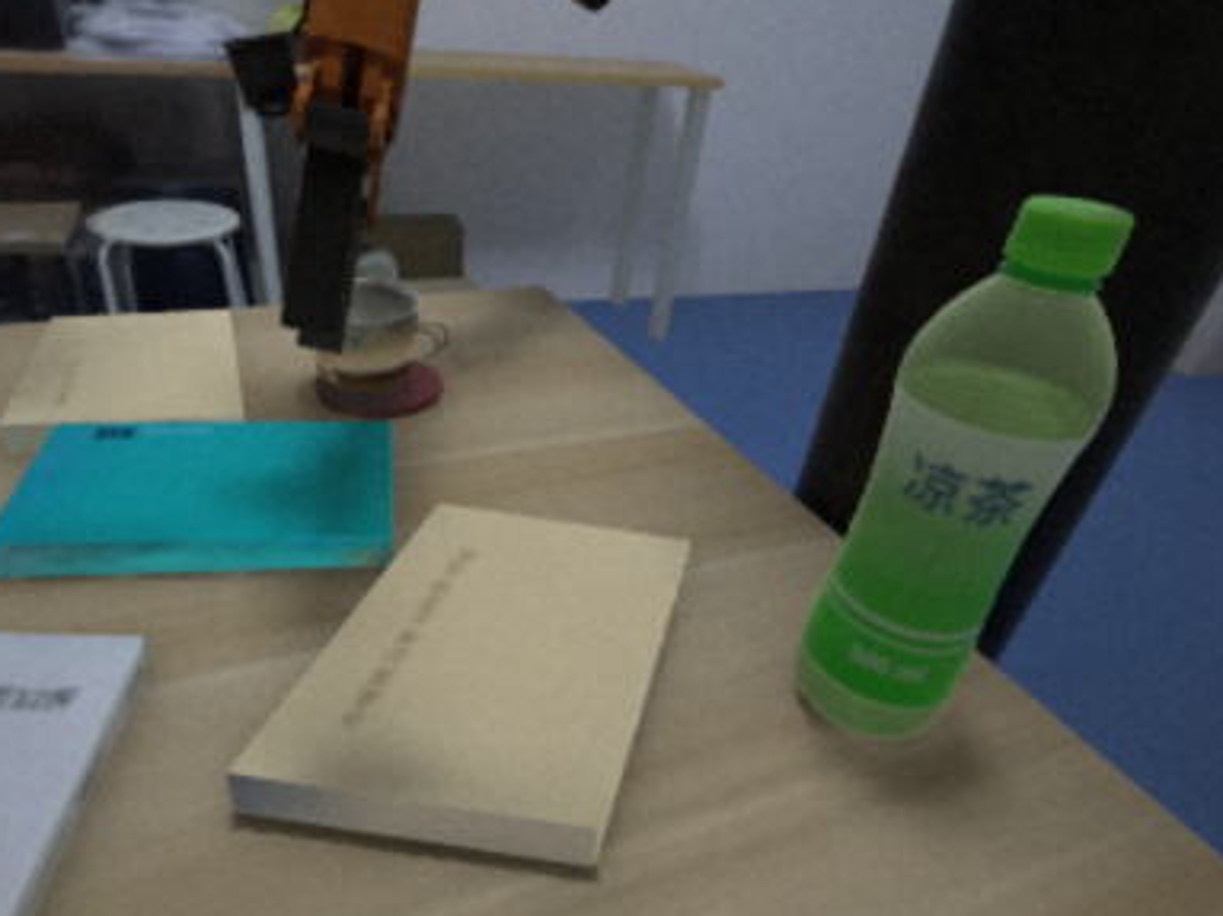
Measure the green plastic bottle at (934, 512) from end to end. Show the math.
True span: about 18.8 cm
Opposite edges: (824, 715), (1066, 274)
Span in the image = sqrt((1066 - 824)^2 + (715 - 274)^2) = 503 px
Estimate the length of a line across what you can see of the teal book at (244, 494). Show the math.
True span: about 19.6 cm
Opposite edges: (6, 501), (391, 490)
Span in the image = sqrt((391 - 6)^2 + (501 - 490)^2) = 385 px
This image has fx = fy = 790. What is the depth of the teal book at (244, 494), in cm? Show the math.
Depth = focal length * true span / span in the image = 790 * 19.6 / 385 = 40.2 cm
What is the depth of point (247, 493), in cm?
42.3
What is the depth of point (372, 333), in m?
0.52
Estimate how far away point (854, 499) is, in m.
0.46
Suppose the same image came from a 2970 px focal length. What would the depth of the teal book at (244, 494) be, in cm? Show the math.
Depth = focal length * true span / span in the image = 2970 * 19.6 / 385 = 151.2 cm
